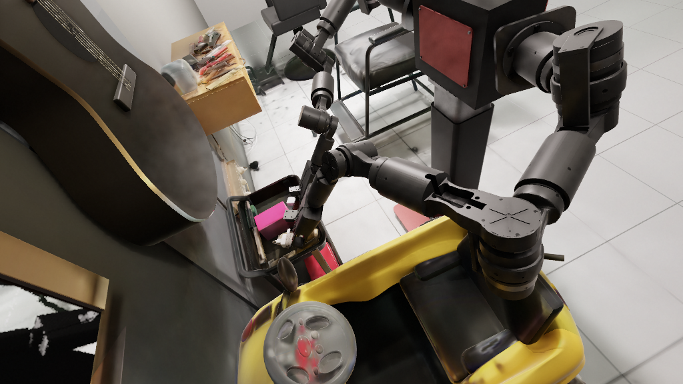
Estimate the distance between the camera and the power strip seen at (231, 171). [cm] Just the number.
=> 134.3
Estimate the distance between the camera and point (89, 236). [cm] Just the number.
=> 45.1
Estimate the distance between the camera and the black chair seen at (391, 57). [cm] Just the number.
=> 163.6
Estimate the distance between the camera and the guitar seen at (121, 149). [cm] Just the number.
=> 44.0
